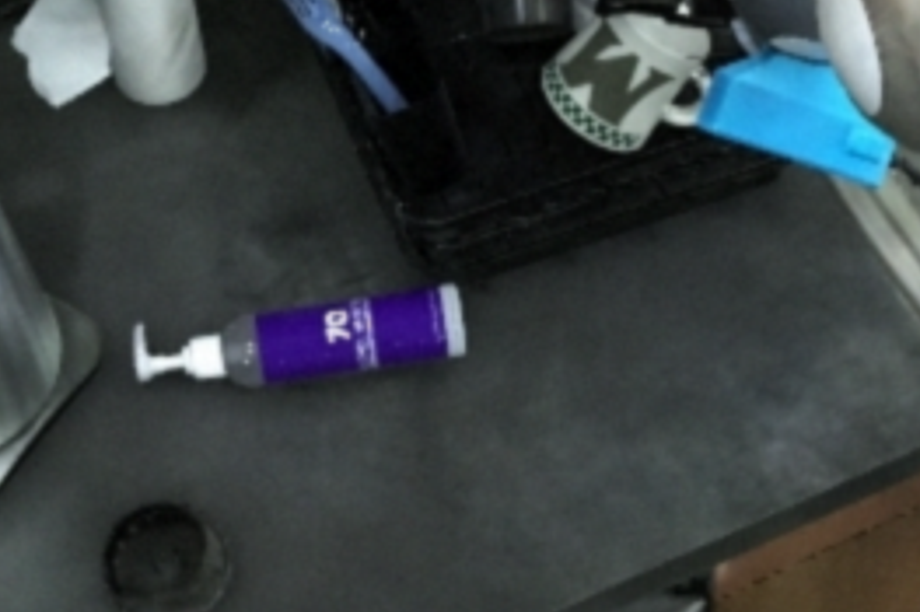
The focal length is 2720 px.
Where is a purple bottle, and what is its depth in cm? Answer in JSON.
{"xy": [365, 333], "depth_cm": 175.1}
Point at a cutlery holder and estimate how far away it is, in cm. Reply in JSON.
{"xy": [418, 152], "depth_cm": 176.4}
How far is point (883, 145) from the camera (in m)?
1.669
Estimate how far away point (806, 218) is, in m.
1.855
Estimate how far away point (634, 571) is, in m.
1.700
